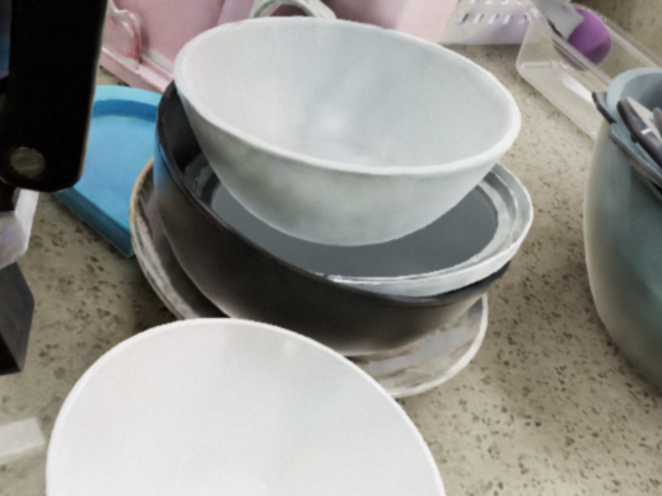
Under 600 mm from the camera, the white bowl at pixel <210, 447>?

yes

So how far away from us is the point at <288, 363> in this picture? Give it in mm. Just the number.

294

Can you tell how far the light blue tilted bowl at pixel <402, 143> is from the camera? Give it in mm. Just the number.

410

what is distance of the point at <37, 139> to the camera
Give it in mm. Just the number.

120

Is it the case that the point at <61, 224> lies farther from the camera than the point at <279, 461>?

yes

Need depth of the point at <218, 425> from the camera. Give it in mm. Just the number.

294

